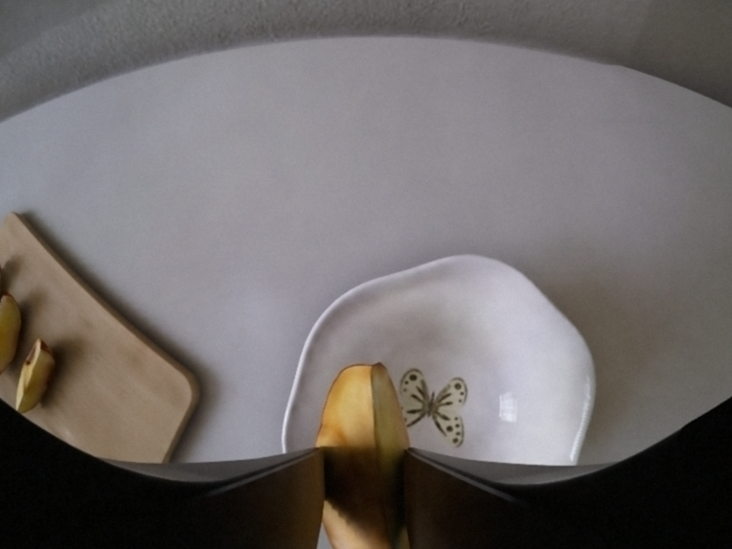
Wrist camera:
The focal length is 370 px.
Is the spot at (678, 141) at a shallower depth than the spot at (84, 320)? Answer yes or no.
no
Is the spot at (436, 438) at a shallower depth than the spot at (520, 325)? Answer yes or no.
no
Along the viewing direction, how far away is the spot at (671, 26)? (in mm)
The camera is 154 millimeters from the spot at (671, 26).
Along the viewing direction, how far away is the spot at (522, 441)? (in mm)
150 millimeters.
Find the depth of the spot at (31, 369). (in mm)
It's roughly 149 millimeters from the lens.
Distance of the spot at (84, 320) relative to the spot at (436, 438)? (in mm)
Roughly 209 millimeters.
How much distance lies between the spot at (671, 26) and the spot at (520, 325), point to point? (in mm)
Just about 255 millimeters.
